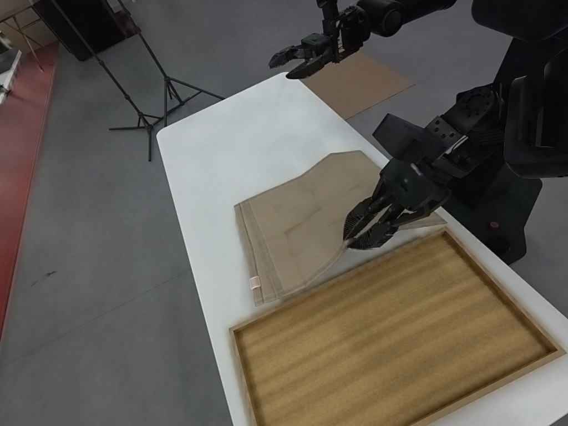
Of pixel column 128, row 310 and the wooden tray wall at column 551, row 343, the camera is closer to the wooden tray wall at column 551, row 343.
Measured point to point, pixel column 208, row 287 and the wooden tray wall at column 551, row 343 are 0.634 metres apart.
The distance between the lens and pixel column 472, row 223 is 1.042 metres.
